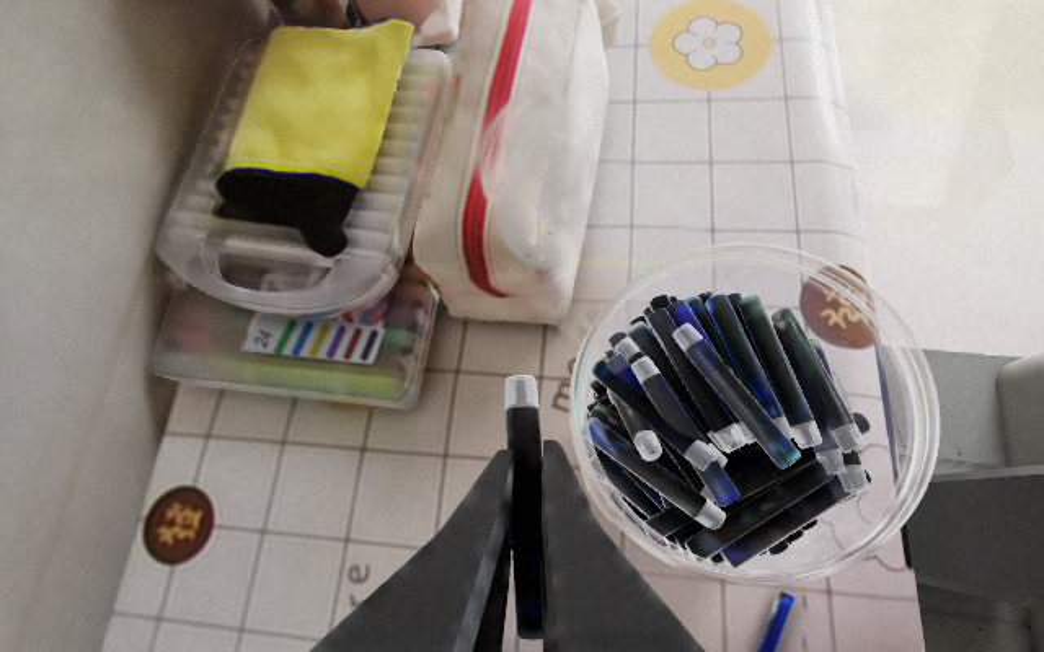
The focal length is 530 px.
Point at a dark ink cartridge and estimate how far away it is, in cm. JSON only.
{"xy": [712, 359], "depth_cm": 16.5}
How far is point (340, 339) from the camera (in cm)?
29.9
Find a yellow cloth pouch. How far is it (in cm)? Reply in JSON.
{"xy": [302, 82], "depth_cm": 30.5}
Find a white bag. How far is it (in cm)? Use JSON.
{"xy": [513, 131], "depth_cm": 25.7}
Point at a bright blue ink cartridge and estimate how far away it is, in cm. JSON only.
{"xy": [774, 623], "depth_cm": 24.7}
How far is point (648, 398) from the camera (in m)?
0.18
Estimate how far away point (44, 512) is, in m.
0.25
